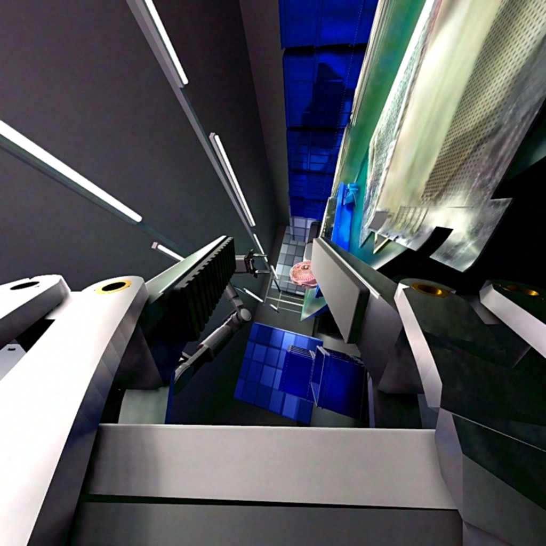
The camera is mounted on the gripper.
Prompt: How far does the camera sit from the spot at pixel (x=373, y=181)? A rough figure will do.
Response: 32 centimetres

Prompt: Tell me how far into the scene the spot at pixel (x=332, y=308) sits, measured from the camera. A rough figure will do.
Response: 7 centimetres

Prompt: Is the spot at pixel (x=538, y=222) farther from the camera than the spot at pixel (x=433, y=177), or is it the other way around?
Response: the spot at pixel (x=538, y=222)

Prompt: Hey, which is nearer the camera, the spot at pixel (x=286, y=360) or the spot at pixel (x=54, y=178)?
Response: the spot at pixel (x=54, y=178)

